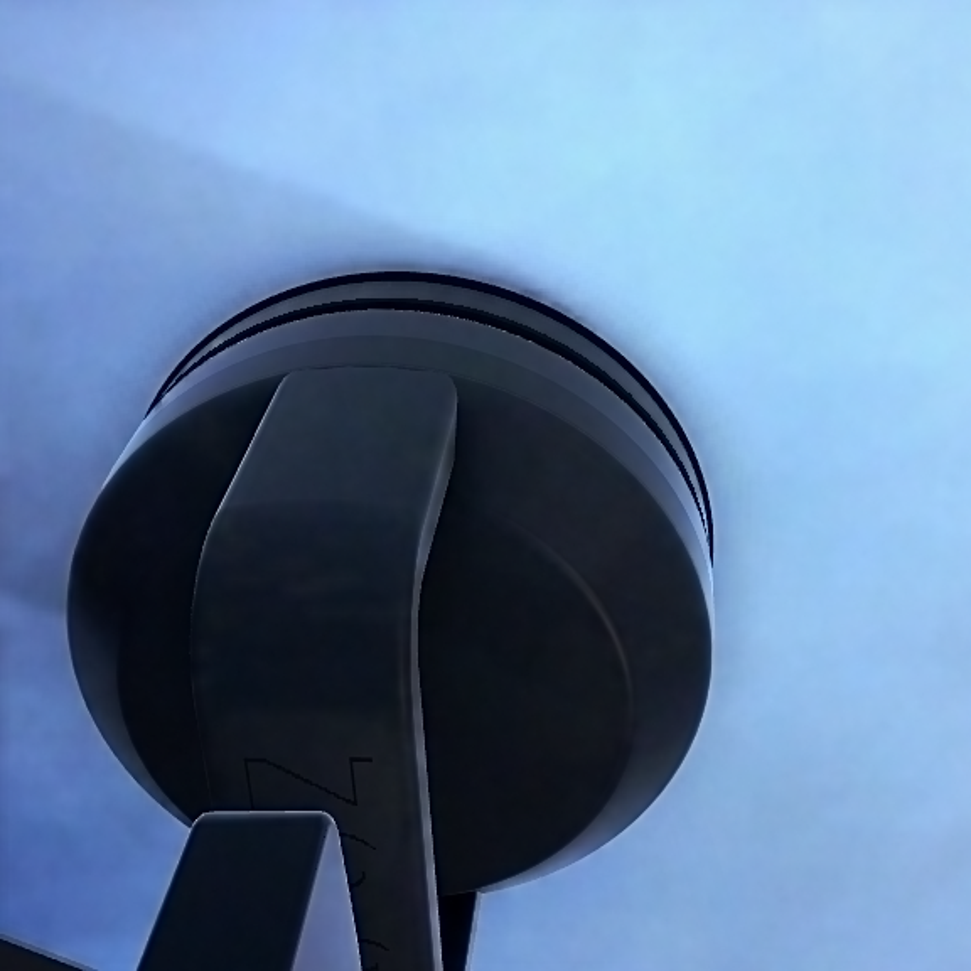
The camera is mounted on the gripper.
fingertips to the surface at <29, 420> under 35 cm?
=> yes
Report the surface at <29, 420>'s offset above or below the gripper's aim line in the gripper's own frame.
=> down by 2.1 cm
